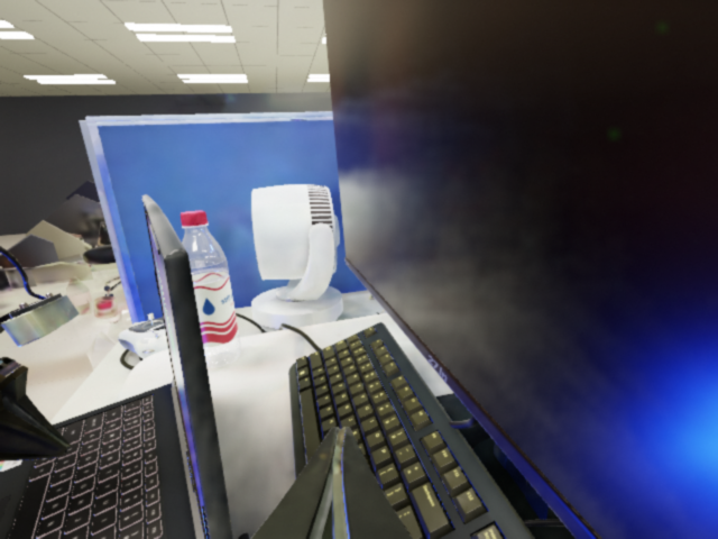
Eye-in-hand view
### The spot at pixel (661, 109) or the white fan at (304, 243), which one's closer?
The spot at pixel (661, 109) is in front.

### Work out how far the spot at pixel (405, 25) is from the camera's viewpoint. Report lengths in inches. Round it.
Its depth is about 8 inches.

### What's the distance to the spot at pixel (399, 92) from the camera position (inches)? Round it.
About 9 inches.

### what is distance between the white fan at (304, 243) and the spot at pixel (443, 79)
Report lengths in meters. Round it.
Roughly 0.50 meters.

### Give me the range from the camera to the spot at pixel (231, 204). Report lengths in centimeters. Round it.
The spot at pixel (231, 204) sits about 82 centimeters away.

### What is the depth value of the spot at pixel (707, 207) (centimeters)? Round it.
Estimated at 8 centimeters.

